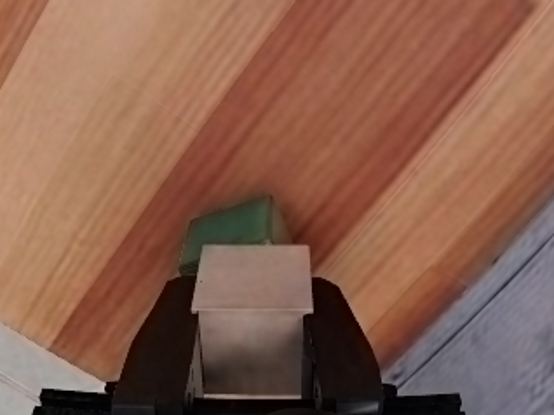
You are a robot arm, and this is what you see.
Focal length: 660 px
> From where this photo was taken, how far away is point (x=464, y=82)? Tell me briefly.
18.9 cm or so.
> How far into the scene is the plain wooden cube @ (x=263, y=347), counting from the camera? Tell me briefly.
I'd estimate 16.0 cm.
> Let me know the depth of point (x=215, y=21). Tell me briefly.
18.1 cm, roughly.
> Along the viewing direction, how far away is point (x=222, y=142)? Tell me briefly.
Somewhere near 19.8 cm.
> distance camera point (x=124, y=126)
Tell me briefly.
19.6 cm.
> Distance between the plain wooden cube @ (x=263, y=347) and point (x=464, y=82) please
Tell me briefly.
Around 9.7 cm.
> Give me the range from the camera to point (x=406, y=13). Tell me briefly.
I'd estimate 17.9 cm.
